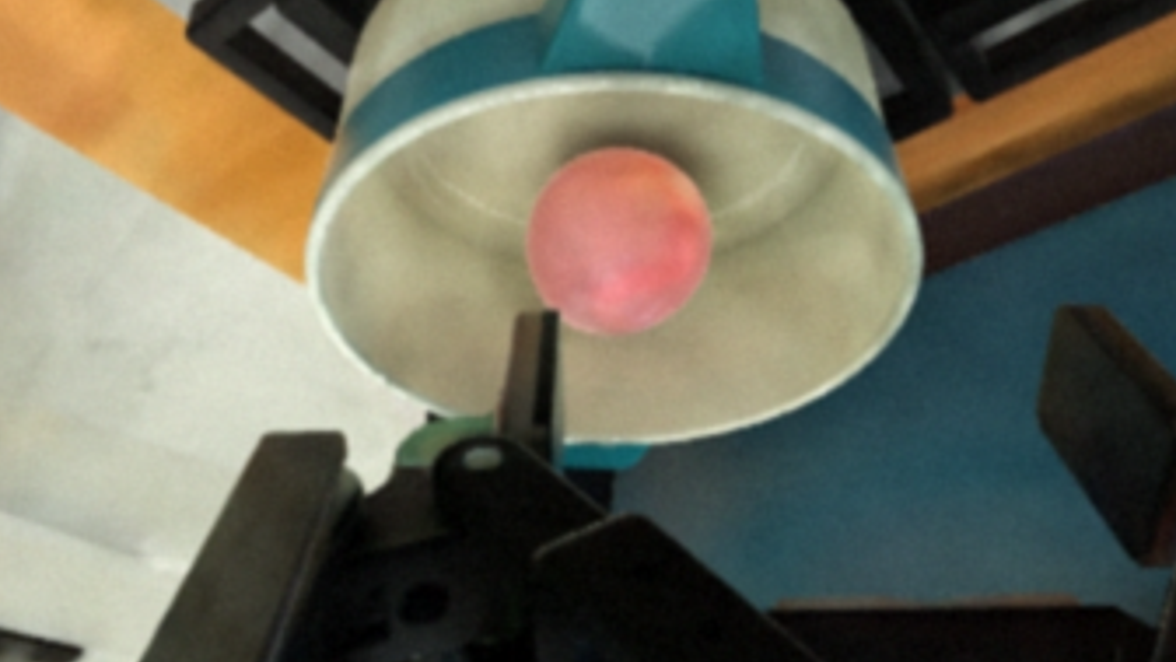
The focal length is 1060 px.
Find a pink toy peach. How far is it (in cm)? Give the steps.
Position in the image: (603, 239)
Endpoints: (553, 177), (681, 305)
Apparent size = √((681 - 553)² + (305 - 177)²) = 181 px
True size ≈ 4.3 cm
Distance = focal length × true size / apparent size = 1060 × 4.3 / 181 = 25.2 cm
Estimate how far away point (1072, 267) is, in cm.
26.5
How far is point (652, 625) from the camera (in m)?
0.089
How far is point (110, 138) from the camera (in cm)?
31.2
